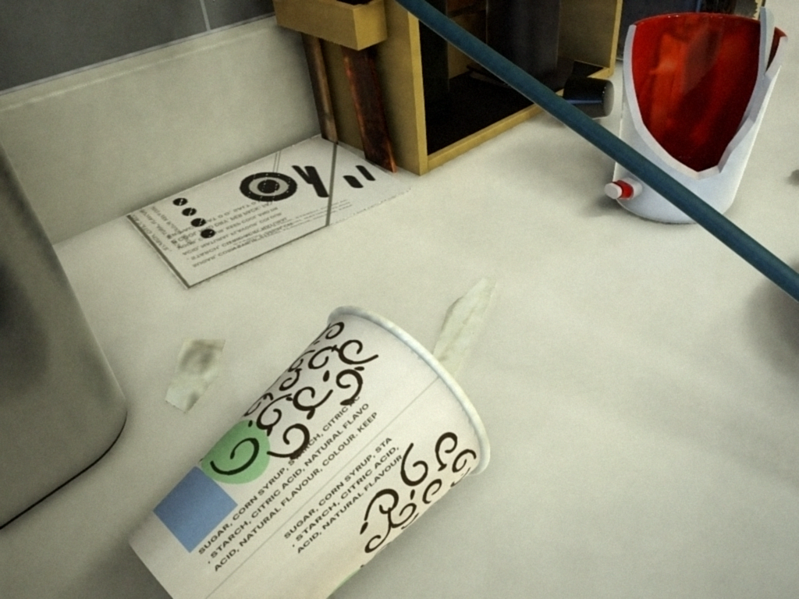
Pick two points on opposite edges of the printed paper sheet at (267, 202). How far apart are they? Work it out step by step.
True span ≈ 17.5 cm
Edge pixels: (156, 252), (364, 160)
Apparent span = √((364 - 156)² + (252 - 160)²) = 227 px
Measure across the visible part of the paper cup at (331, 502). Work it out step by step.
True span ≈ 6.8 cm
Edge pixels: (239, 418), (382, 549)
Apparent span = √((382 - 239)² + (549 - 418)²) = 194 px
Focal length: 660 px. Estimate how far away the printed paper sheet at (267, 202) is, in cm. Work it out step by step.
Depth = focal length × true span / apparent span = 660 × 17.5 / 227 = 50.9 cm
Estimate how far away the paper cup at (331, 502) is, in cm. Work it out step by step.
Depth = focal length × true span / apparent span = 660 × 6.8 / 194 = 23.1 cm
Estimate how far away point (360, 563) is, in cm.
23.1
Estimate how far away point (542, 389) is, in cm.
32.7
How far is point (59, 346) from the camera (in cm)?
27.6
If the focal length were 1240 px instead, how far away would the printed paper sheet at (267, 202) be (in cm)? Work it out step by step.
Depth = focal length × true span / apparent span = 1240 × 17.5 / 227 = 95.6 cm
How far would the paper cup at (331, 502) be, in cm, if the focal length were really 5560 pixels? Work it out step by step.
Depth = focal length × true span / apparent span = 5560 × 6.8 / 194 = 194.9 cm
